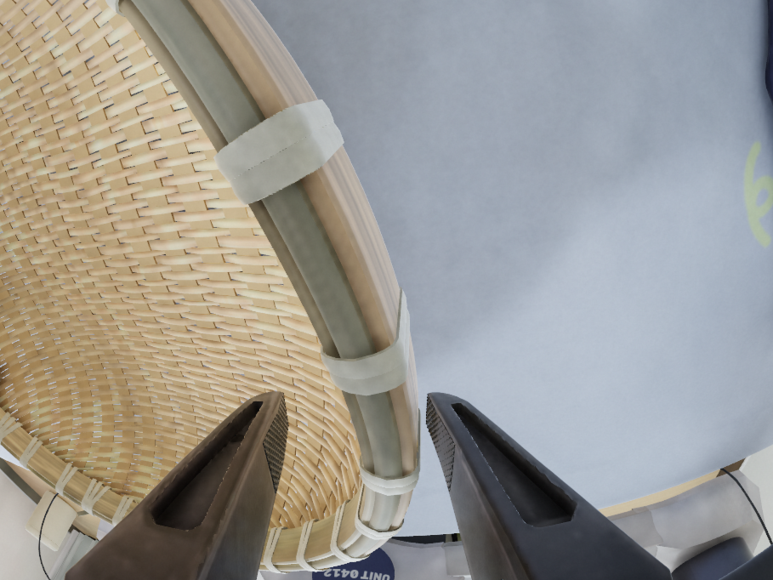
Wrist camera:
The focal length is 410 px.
<question>Left/right offset of the point at (51,222) with respect to the end effector? Measure in cm. A rough figure will do. Reply in plain English.</question>
<answer>From here, 14 centimeters left.</answer>
<question>pointing line of jaws within 3 centimeters of the point at (431,230)
Write 1 for yes and 0 for no.</question>
<answer>0</answer>
<question>How far do the fingertips need to slide left or right to match up with the point at (621,368)? Measure in cm. A rough figure will do. Reply in plain English.</question>
<answer>Best guess: 14 centimeters right.</answer>
<question>How far does the arm still need to advance before the fingertips are even with the point at (51,222)? Measure in cm. A rough figure will do. Reply in plain English.</question>
<answer>About 7 centimeters, forward only.</answer>
<question>After a 20 centimeters push forward along its pointing axis, is the end effector still shy of the point at (431,230)? Write 1 for yes and 0 for no.</question>
<answer>0</answer>
<question>What advance is still needed to bring the fingertips level with the point at (621,368)? Measure in cm. A rough figure will do. Reply in plain English.</question>
<answer>Close to 7 centimeters.</answer>
<question>State the up/down offset of the point at (51,222) from the gripper's pointing line in the gripper's frame. Measure in cm. A rough figure will do. Reply in plain English.</question>
<answer>Nudge it 5 centimeters up.</answer>
